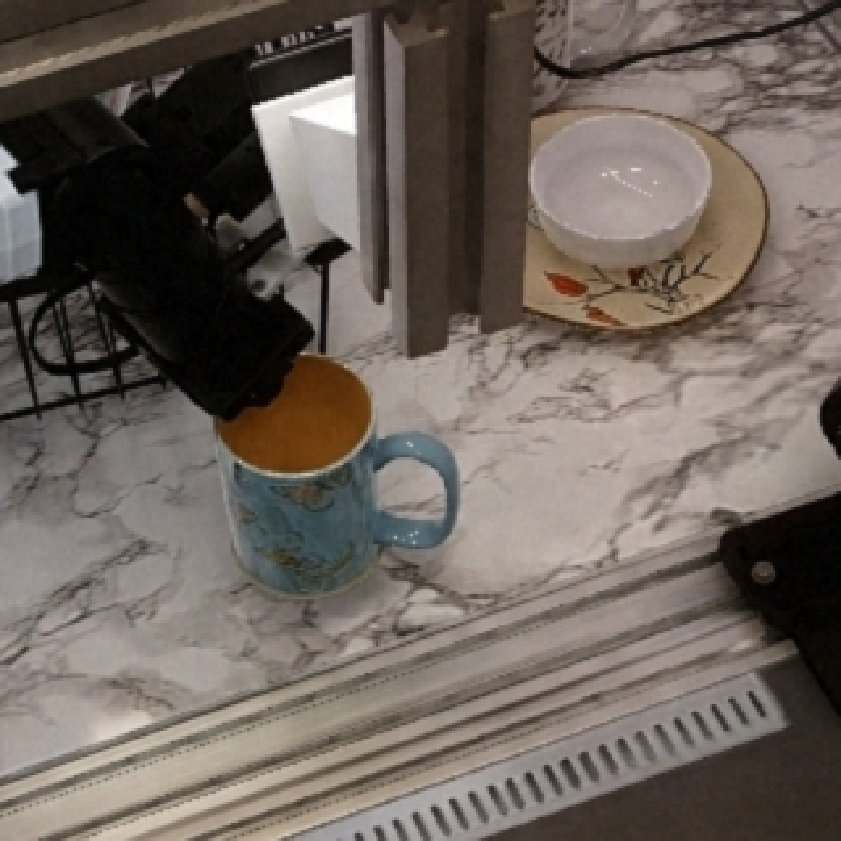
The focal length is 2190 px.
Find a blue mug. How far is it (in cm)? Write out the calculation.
Pixel: (324, 461)
Edge pixels: (283, 387), (373, 567)
Size in pixels = √((373 - 283)² + (567 - 387)²) = 201 px
True size ≈ 11.1 cm
Depth = focal length × true size / size in pixels = 2190 × 11.1 / 201 = 120.9 cm
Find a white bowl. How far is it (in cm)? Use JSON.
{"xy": [650, 211], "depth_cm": 139.0}
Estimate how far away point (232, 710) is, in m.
1.216
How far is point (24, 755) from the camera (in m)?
1.211
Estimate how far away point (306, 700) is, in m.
1.225
